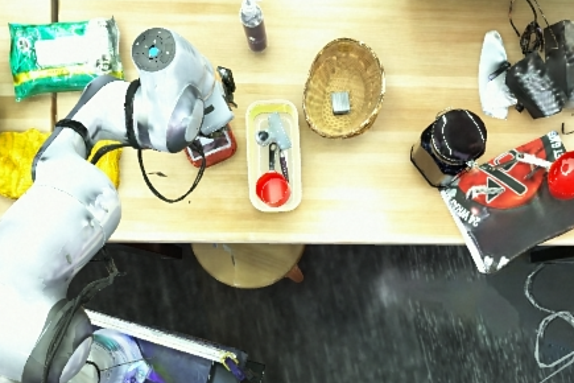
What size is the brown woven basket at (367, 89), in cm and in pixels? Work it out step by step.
Actual size: about 22.1 cm
Edge pixels: (328, 137), (360, 41)
Size in pixels = sqrt((360 - 328)^2 + (137 - 41)^2) = 101 px
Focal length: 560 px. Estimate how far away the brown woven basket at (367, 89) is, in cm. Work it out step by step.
Depth = focal length * actual size / size in pixels = 560 * 22.1 / 101 = 122.5 cm
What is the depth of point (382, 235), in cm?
128.8
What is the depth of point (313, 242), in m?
1.284
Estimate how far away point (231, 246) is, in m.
1.587
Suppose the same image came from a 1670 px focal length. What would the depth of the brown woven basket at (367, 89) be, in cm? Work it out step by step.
Depth = focal length * actual size / size in pixels = 1670 * 22.1 / 101 = 365.4 cm
